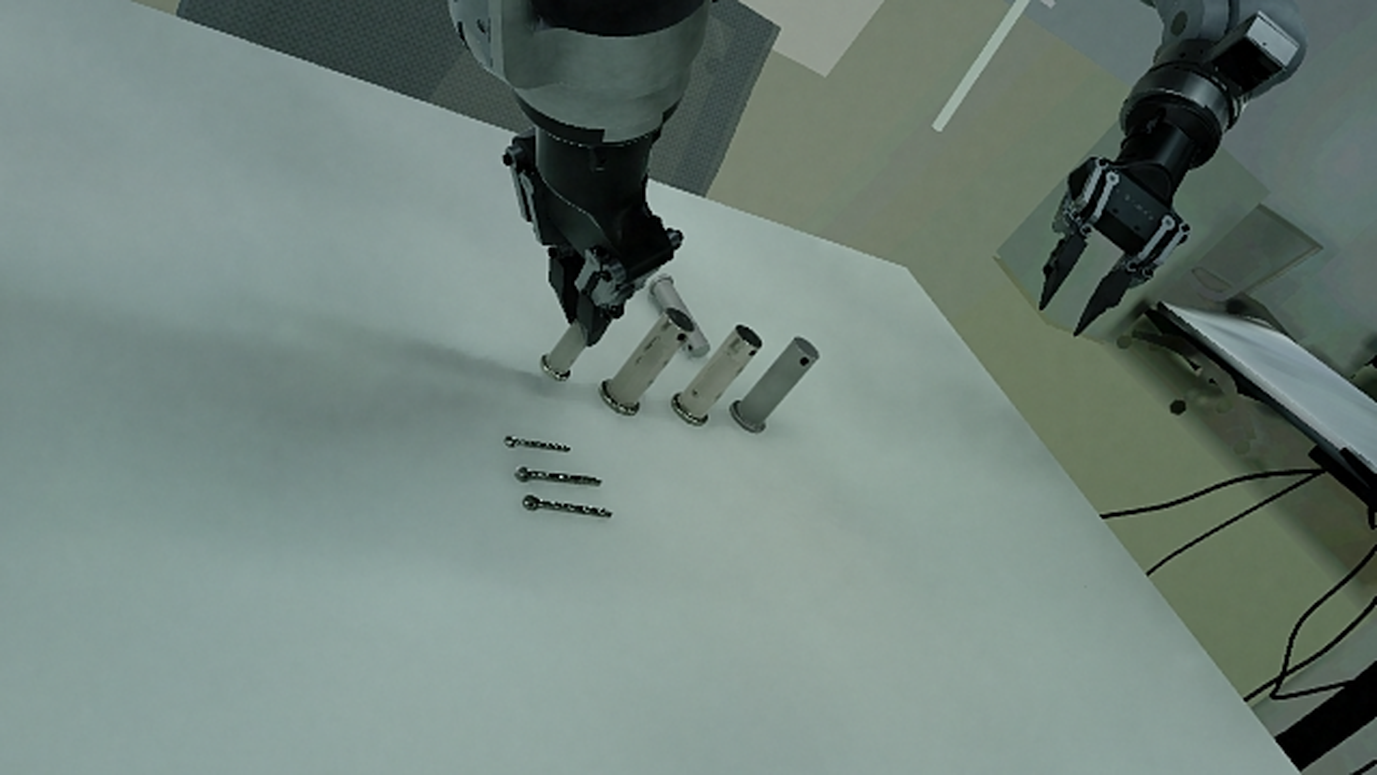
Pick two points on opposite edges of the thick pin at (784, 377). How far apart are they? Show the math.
Physical span ≈ 6.7 cm
Edges: (740, 424), (814, 346)
Span in the image = √((814 - 740)² + (424 - 346)²) = 108 px
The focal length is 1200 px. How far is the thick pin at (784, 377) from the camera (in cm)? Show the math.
Distance = focal length × physical span / span in the image = 1200 × 6.7 / 108 = 74.4 cm
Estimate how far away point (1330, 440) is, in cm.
93.9
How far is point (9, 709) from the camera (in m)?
0.358
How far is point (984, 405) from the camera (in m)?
1.049
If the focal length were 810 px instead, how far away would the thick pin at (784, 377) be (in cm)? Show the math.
Distance = focal length × physical span / span in the image = 810 × 6.7 / 108 = 50.2 cm
